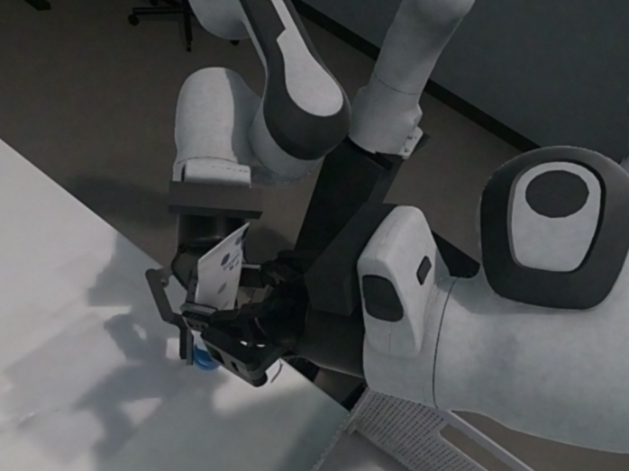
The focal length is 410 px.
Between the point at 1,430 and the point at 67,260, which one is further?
the point at 67,260

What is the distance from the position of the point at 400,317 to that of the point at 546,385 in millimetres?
83

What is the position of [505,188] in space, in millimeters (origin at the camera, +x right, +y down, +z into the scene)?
(115, -28, 241)

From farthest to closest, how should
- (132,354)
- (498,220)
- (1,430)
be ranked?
(132,354) → (1,430) → (498,220)

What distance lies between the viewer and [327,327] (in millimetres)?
276

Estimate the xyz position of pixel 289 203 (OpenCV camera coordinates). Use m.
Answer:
(-0.104, -0.145, 1.914)

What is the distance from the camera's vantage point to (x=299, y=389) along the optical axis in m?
0.510

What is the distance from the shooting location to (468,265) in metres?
1.238

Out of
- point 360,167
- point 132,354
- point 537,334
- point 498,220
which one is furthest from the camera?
point 360,167

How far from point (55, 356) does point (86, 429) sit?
92 millimetres

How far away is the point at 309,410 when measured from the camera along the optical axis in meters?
0.494

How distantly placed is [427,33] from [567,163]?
0.583 meters

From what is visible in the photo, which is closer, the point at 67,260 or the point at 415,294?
the point at 415,294

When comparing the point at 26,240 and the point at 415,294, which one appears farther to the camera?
the point at 26,240

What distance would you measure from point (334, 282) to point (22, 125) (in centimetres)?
202.9

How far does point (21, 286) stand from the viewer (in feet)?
1.701

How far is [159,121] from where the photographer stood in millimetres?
2077

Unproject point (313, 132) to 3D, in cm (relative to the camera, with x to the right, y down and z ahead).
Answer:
(0.1, -10.9, 44.9)

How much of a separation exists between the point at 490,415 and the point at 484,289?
0.245 feet

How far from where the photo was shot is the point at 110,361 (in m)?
0.481

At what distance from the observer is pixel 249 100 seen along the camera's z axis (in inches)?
21.27

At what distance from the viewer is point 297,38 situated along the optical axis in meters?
0.483

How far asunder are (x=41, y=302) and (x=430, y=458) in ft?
1.580
